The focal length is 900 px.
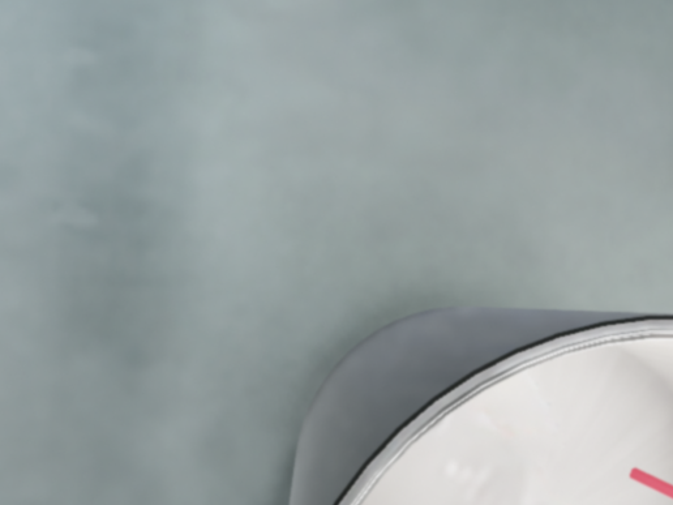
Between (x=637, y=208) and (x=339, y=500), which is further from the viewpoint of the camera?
(x=637, y=208)

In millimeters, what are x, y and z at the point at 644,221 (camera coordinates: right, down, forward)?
(90, -9, 261)

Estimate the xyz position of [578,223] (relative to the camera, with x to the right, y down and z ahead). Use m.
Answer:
(0.070, -0.008, 0.261)

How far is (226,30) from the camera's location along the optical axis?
0.26 meters

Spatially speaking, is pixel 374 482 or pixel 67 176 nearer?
pixel 374 482

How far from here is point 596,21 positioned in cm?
26.4

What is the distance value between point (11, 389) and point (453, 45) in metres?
0.16

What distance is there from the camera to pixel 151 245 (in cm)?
25.8

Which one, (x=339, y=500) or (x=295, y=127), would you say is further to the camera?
(x=295, y=127)

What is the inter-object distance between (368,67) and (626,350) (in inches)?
4.70

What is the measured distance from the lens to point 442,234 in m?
0.26

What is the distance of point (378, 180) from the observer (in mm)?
260

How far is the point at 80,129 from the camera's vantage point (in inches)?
10.20

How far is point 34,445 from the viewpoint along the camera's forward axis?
25.4 cm

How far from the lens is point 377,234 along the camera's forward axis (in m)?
0.26

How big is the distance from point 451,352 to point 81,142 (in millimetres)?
166

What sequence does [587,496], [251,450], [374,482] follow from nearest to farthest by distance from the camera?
1. [374,482]
2. [587,496]
3. [251,450]

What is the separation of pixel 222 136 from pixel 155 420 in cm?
8.3

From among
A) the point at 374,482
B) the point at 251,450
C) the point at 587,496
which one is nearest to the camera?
the point at 374,482

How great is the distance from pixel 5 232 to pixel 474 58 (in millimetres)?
144

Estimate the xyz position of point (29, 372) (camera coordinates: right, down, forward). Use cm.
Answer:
(-8.7, 3.4, 25.5)

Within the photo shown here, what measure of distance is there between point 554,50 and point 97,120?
0.13m

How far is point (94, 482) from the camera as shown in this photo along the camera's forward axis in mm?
254
